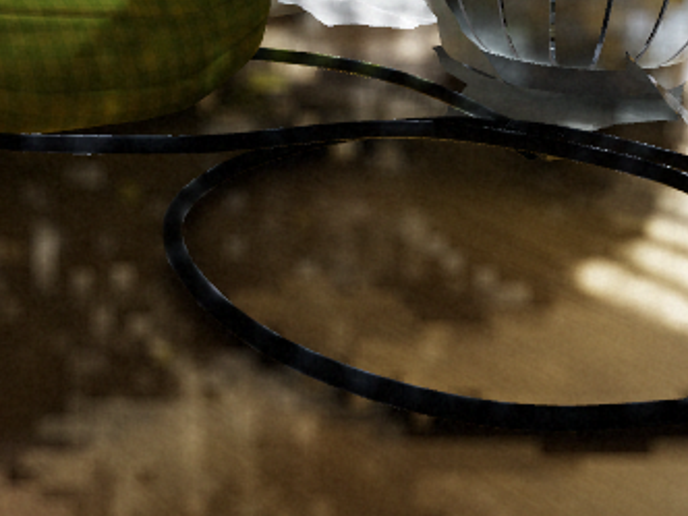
Query: How much further from the camera does the yellow-green banana at (108, 40) appear to be than point (500, 241) (cm)?
Result: 9 centimeters.
Query: Point (129, 197) further away than point (146, 131)? Write 1 for yes and 0 for no.
Result: 0
Query: Compute the depth of point (13, 235) in camera coordinates. (Unit: cm)
Result: 44 centimeters.
Query: Give the depth of point (307, 266) relative to the camera. (Unit: cm)
Result: 43 centimeters.
Query: Tell me if point (562, 179) is nearer to the camera than 100 centimeters. Write 1 for yes and 0 for no.
Result: 1
Query: What's the camera depth reading for point (56, 313) (cm)?
Result: 39 centimeters.
Query: Calculate the distance from point (13, 235) to the yellow-green banana at (108, 40). (Unit: cm)
Result: 14 centimeters.
